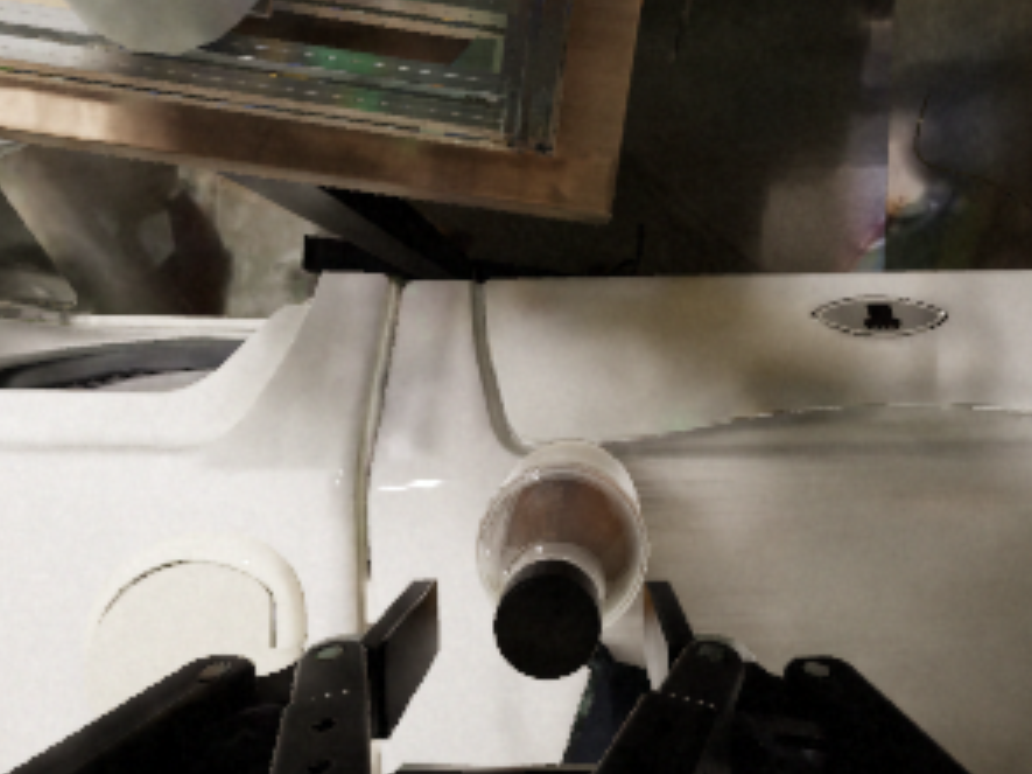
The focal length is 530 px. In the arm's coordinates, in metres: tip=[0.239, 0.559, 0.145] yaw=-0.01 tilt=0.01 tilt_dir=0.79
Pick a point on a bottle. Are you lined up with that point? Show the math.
Bottle: at (610, 530)
Where the gripper would land: (558, 538)
Offset right in the picture: about 0.020 m
Offset up in the picture: about 0.012 m
Picture right, in the arm's axes = (cos(yaw), sin(yaw)) = (cos(-0.01), sin(-0.01)) = (1.000, -0.010)
Picture up, in the arm's axes = (-sin(yaw), cos(yaw)) = (0.010, 1.000)
Move = offset right * picture right + offset up * picture up = 0.020 * (1.000, -0.010) + 0.012 * (0.010, 1.000) = (0.020, 0.012) m
Target = tip + move = (0.239, 0.559) + (0.020, 0.012) = (0.259, 0.571) m
Length of the move = sqrt(0.020^2 + 0.012^2) = 0.023 m
Lined up (within 0.02 m)? 0.023 >= 0.02, so no
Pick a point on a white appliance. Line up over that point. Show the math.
White appliance: at (907, 334)
Where the gripper would land: (558, 538)
Offset right in the picture: about 0.231 m
Offset up in the picture: about 0.092 m
Picture right, in the arm's axes = (cos(yaw), sin(yaw)) = (cos(-0.01), sin(-0.01)) = (1.000, -0.010)
Picture up, in the arm's axes = (-sin(yaw), cos(yaw)) = (0.010, 1.000)
Move = offset right * picture right + offset up * picture up = 0.231 * (1.000, -0.010) + 0.092 * (0.010, 1.000) = (0.232, 0.090) m
Target = tip + move = (0.239, 0.559) + (0.232, 0.090) = (0.471, 0.649) m
Length of the move = sqrt(0.232^2 + 0.090^2) = 0.249 m
Already lined up (within 0.02 m)? 0.249 >= 0.02, so no
